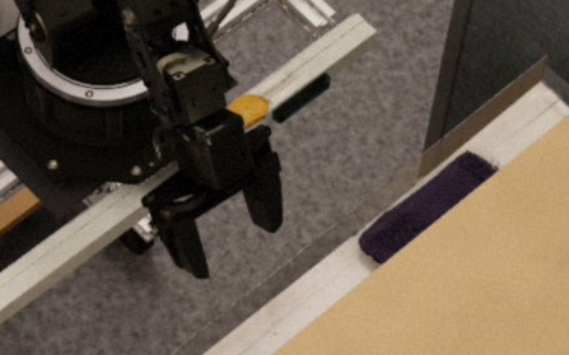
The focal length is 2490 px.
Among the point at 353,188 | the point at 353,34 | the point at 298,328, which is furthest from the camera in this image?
the point at 353,188

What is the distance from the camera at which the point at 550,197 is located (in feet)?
3.887

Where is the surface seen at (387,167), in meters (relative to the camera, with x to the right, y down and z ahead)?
(0.101, -0.010, 2.432)

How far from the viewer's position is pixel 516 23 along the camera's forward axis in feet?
6.161

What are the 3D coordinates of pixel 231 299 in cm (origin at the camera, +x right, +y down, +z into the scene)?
(-5.1, 11.6, 235.0)

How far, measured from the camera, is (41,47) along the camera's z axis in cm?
160.0

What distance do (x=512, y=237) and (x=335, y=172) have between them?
1.255 m

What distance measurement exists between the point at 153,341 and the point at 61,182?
0.679 metres

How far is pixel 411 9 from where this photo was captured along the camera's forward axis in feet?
8.288

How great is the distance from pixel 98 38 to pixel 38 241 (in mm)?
793

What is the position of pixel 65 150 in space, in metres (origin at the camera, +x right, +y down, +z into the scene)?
(-0.146, -0.018, 1.655)

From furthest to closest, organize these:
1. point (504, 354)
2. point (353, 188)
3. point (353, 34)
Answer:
point (353, 188), point (353, 34), point (504, 354)

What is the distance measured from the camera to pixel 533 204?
3.880ft

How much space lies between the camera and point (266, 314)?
162.9cm

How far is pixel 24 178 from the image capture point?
1.662m

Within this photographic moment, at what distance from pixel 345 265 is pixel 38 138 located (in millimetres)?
221

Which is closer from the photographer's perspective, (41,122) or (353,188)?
(41,122)

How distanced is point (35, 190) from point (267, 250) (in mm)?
739

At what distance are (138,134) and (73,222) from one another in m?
0.073

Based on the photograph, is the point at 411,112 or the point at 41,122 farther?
the point at 411,112

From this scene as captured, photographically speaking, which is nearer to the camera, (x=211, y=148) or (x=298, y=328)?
(x=211, y=148)

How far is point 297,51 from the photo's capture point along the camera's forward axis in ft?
8.180

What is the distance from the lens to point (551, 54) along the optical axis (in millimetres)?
1864
